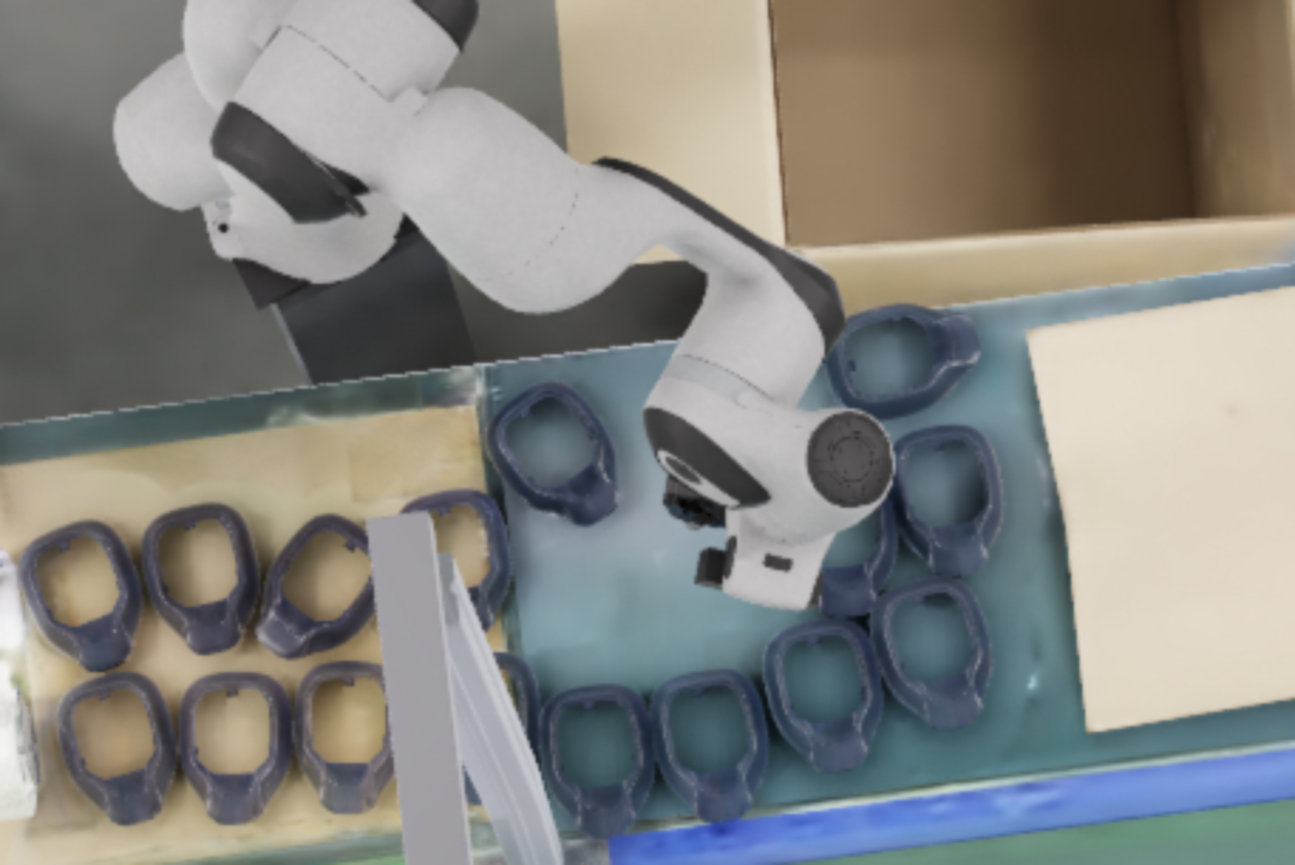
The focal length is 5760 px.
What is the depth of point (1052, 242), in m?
4.599
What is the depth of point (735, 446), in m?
4.114
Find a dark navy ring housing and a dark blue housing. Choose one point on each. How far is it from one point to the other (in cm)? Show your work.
Dark navy ring housing: pixel (256, 787), depth ~ 449.8 cm
Dark blue housing: pixel (860, 585), depth ~ 451.1 cm
Difference across the image ~ 49.7 cm
Depth difference = 451.1 - 449.8 = 1.3 cm
Total distance = sqrt(difference across the image**2 + depth difference**2) = sqrt(49.7**2 + 1.3**2) = 49.7 cm
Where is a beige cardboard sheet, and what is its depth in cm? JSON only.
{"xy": [1251, 562], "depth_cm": 451.8}
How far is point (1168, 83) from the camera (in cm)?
504.5
